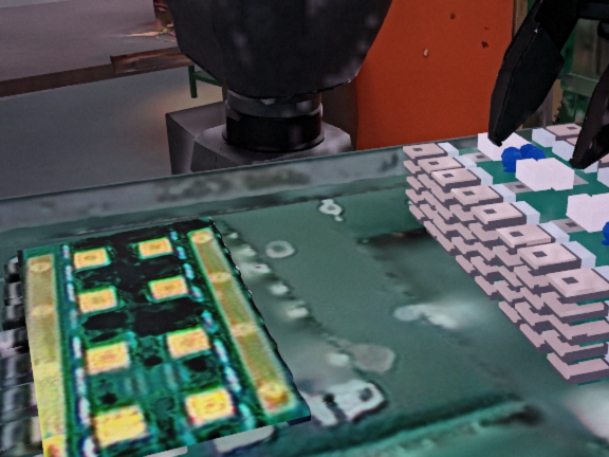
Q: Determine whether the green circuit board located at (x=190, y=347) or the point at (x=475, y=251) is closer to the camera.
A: I'd say the green circuit board located at (x=190, y=347).
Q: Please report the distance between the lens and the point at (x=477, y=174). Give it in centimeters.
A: 39.5 cm from the camera.
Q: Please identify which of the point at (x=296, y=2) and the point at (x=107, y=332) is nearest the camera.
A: I'd say the point at (x=107, y=332).
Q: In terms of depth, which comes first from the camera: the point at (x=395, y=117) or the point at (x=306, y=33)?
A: The point at (x=306, y=33) is in front.
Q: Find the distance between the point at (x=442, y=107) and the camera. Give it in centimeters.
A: Roughly 118.5 cm from the viewpoint.
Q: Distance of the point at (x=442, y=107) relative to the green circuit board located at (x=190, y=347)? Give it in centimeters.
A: I get 92.3 cm.
